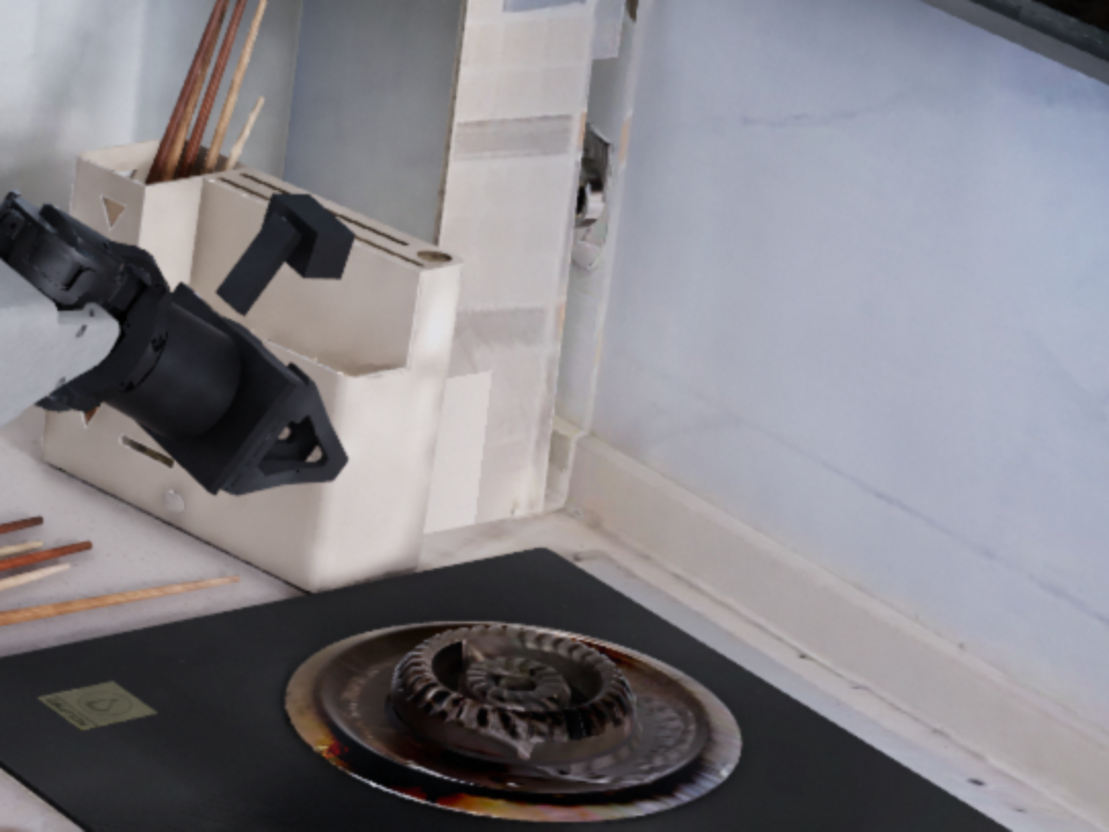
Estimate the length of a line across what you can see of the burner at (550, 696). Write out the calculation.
Real span ≈ 12.0 cm
Edges: (393, 679), (636, 706)
Apparent span = √((636 − 393)² + (706 − 679)²) = 244 px
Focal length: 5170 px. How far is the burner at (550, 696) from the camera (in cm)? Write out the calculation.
Depth = focal length × real span / apparent span = 5170 × 12.0 / 244 = 254.3 cm
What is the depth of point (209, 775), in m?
2.46
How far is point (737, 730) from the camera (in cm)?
256.0
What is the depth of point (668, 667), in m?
2.62
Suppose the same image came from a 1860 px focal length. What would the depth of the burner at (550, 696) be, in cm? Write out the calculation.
Depth = focal length × real span / apparent span = 1860 × 12.0 / 244 = 91.5 cm
